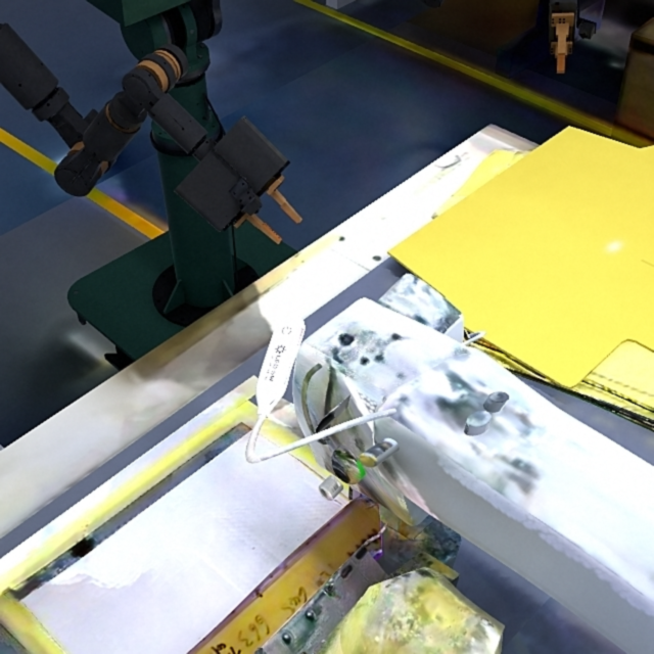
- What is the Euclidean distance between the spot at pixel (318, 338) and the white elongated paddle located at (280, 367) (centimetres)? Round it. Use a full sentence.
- In the real scene, the spot at pixel (318, 338) and the white elongated paddle located at (280, 367) are separated by 5 cm, point to point.
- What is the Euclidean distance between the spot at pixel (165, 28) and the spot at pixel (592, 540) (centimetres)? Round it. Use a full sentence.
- In the real scene, the spot at pixel (165, 28) and the spot at pixel (592, 540) are separated by 129 cm, point to point.
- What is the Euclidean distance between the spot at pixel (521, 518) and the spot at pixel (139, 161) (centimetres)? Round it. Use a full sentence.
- In the real scene, the spot at pixel (521, 518) and the spot at pixel (139, 161) are separated by 252 cm, point to point.
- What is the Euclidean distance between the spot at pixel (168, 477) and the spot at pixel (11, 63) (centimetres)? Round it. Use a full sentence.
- In the real scene, the spot at pixel (168, 477) and the spot at pixel (11, 63) are separated by 76 cm, point to point.
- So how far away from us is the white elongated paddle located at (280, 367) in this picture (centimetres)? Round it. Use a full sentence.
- The white elongated paddle located at (280, 367) appears at a camera distance of 94 cm.
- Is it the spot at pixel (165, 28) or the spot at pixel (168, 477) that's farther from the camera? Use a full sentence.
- Looking at the spot at pixel (165, 28) and the spot at pixel (168, 477), the one further back is the spot at pixel (165, 28).
